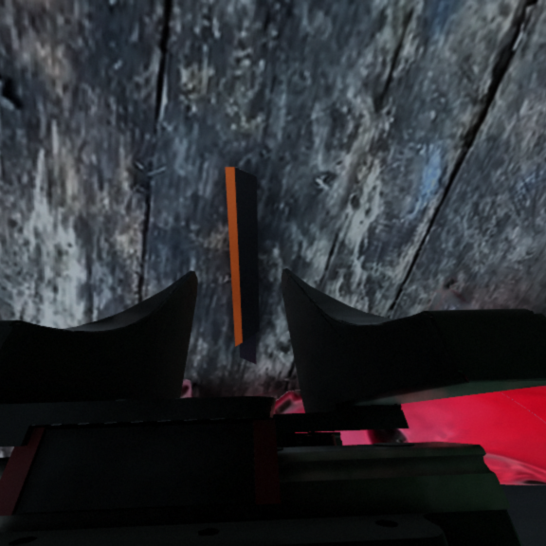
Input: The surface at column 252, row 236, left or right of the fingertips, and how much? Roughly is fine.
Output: 1 cm to the right
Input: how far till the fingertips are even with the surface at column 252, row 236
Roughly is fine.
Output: 3 cm
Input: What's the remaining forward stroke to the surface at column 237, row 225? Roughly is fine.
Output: 3 cm
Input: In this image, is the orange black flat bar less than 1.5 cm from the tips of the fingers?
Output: nope
